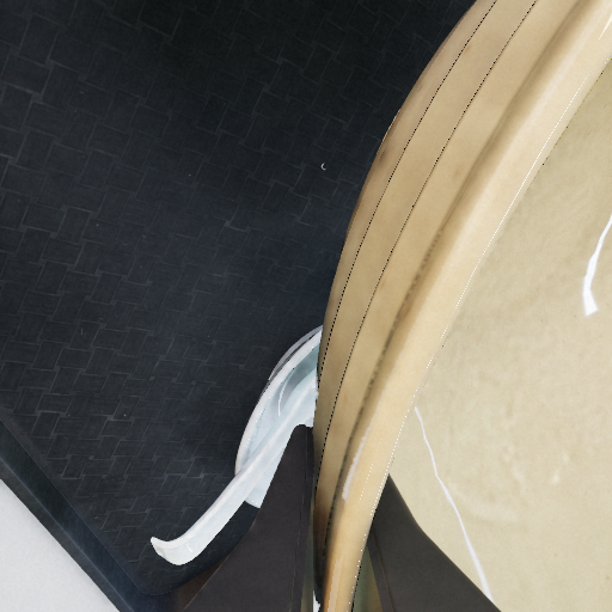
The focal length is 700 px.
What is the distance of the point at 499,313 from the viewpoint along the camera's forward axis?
0.206m

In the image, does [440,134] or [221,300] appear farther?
[221,300]

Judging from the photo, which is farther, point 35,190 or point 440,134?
point 35,190

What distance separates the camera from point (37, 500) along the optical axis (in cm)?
28.8

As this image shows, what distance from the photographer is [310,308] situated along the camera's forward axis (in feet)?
1.086

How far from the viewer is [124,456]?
0.316 m

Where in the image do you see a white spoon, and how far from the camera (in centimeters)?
[188,544], 28.6 centimeters

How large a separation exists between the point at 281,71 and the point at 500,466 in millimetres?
158

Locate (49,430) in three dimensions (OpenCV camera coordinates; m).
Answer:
(-0.104, 0.051, 0.286)

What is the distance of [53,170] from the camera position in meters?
0.231

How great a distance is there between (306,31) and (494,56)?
7.63 inches

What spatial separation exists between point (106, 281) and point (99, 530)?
135 mm

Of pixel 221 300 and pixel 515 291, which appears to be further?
pixel 221 300

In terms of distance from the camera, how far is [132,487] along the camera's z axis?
32.8cm

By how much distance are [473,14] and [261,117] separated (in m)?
0.175

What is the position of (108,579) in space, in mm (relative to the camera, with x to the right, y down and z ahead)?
(-95, 131, 337)

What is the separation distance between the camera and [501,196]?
61 millimetres

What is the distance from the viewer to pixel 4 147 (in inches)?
8.64
